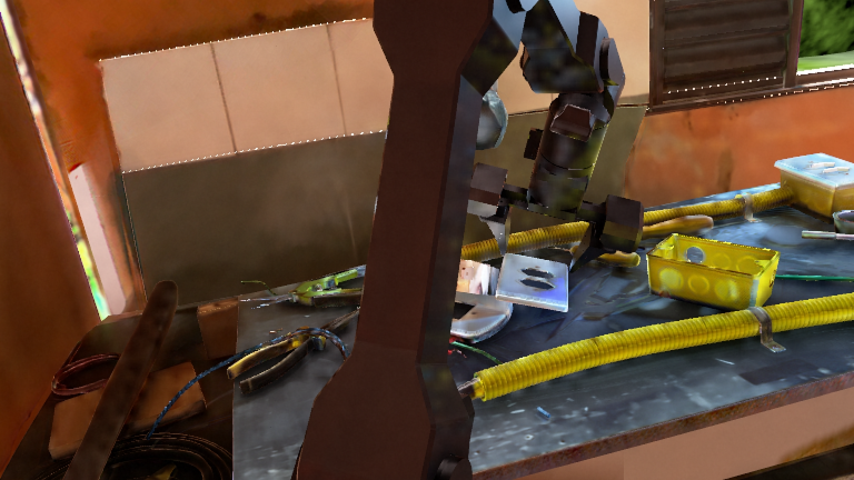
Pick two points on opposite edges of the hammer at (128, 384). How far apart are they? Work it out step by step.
Actual size ≈ 3.6 cm
Edges: (110, 376), (140, 390)
Size in pixels = sqrt((140 - 110)^2 + (390 - 376)^2) = 33 px
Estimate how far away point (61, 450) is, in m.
0.666
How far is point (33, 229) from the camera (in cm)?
87.8
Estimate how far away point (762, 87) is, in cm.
107.8
